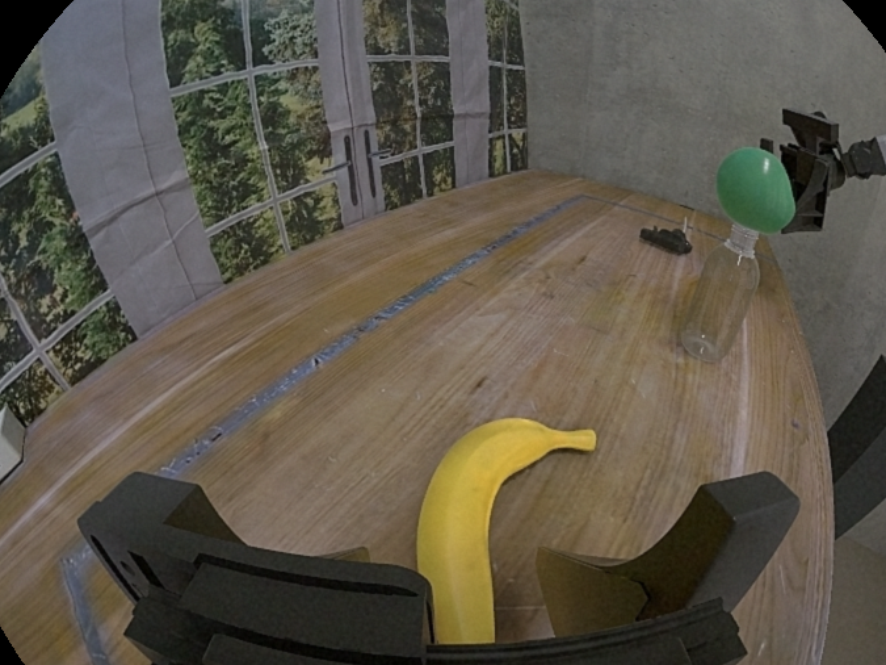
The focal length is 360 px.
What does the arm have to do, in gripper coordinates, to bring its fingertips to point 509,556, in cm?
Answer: 3.2 centimetres right, 3.6 centimetres down, 2.9 centimetres forward.
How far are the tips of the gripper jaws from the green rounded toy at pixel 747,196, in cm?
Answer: 31.2 centimetres.
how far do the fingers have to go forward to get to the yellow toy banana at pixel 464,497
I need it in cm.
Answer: 3.8 centimetres.
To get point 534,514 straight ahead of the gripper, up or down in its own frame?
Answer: Down.
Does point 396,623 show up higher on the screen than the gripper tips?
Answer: No.
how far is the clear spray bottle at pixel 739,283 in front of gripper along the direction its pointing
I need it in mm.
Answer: 144 millimetres.
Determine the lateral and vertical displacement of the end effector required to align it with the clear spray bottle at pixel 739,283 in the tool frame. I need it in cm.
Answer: 24.7 centimetres right, 11.0 centimetres up.
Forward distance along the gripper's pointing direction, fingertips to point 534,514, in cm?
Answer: 5.4 centimetres.
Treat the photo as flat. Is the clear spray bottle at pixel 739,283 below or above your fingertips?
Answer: Above.
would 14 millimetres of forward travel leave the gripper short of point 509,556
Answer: Yes.
